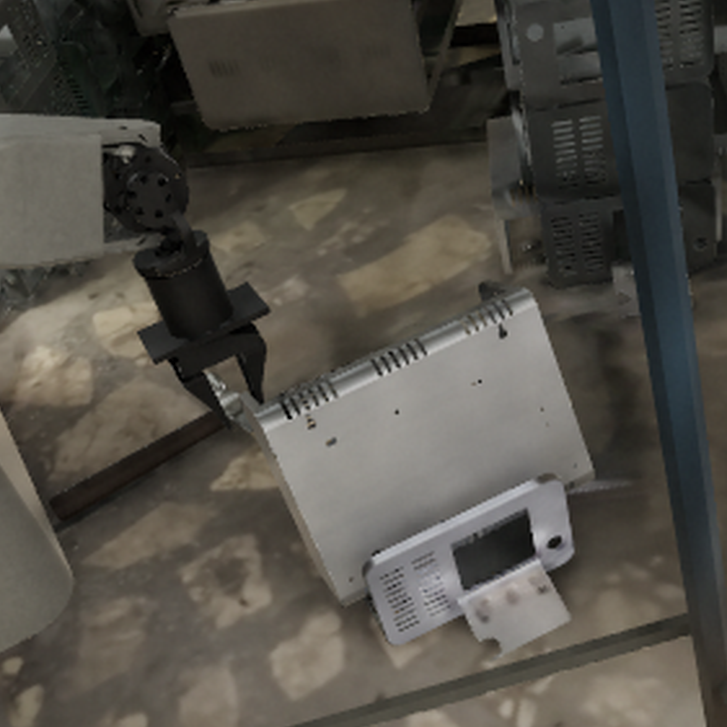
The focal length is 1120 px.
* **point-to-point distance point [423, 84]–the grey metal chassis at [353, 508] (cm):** 70
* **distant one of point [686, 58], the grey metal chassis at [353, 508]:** point [686, 58]
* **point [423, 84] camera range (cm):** 145
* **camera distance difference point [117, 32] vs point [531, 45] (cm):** 48
